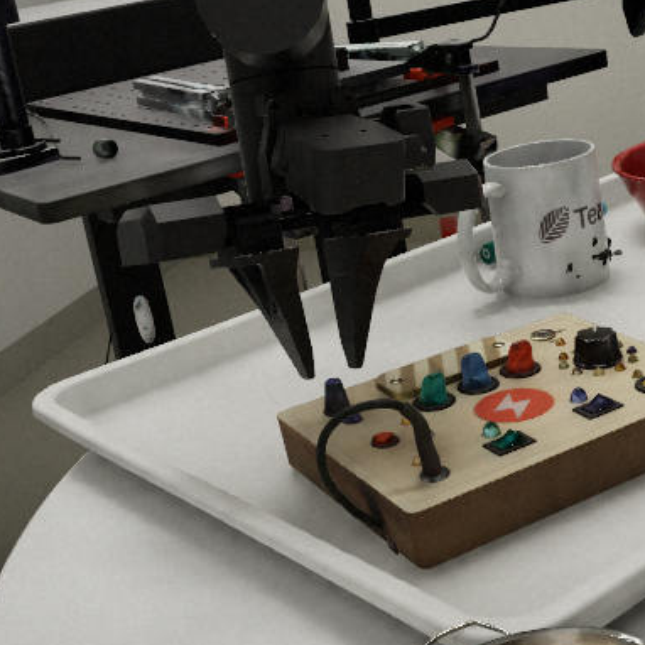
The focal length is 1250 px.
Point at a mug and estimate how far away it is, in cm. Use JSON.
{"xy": [529, 254], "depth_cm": 88.2}
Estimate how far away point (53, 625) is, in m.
0.576
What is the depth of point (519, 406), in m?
0.642
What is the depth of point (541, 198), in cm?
86.7
